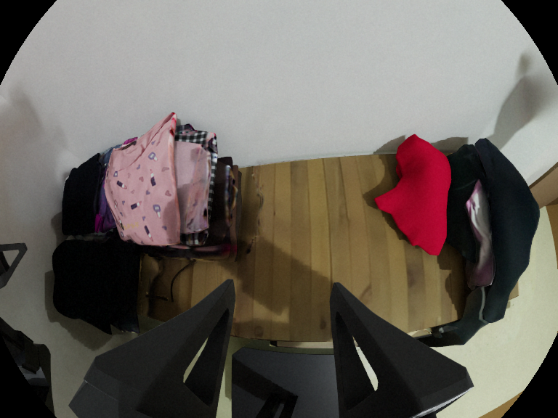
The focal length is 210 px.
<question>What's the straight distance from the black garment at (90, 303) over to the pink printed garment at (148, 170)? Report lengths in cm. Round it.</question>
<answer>45 cm</answer>
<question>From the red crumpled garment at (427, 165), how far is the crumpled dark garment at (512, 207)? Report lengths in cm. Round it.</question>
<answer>25 cm</answer>
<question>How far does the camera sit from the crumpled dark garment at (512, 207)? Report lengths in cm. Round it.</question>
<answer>26 cm</answer>
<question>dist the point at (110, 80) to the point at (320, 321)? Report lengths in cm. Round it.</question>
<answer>74 cm</answer>
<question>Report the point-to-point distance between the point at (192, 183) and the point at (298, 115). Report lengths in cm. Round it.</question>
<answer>29 cm</answer>
